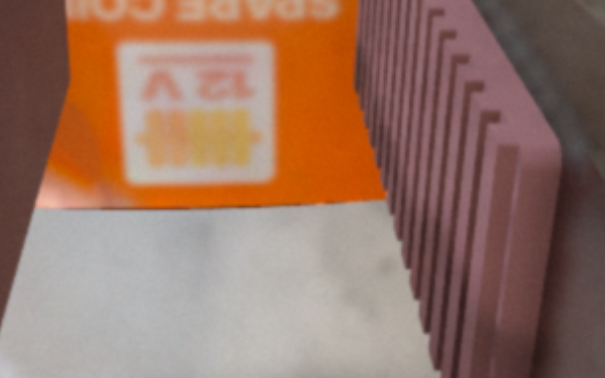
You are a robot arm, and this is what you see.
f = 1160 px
| Euclidean the spot at pixel x=463, y=183–the spot at pixel x=252, y=115 (centimeters) | 8.5 |
| the spot at pixel x=404, y=94 depth estimate (centimeters) | 8.3 |
| measured distance the spot at pixel x=180, y=165 to the spot at pixel x=499, y=58 (centimeters) | 8.6 |
| lens-to-spot at pixel x=463, y=183 distance (centimeters) | 6.3 |
| the spot at pixel x=499, y=58 distance from lens (centimeters) | 6.6 |
| camera range to the spot at pixel x=252, y=115 (centimeters) | 14.6 |
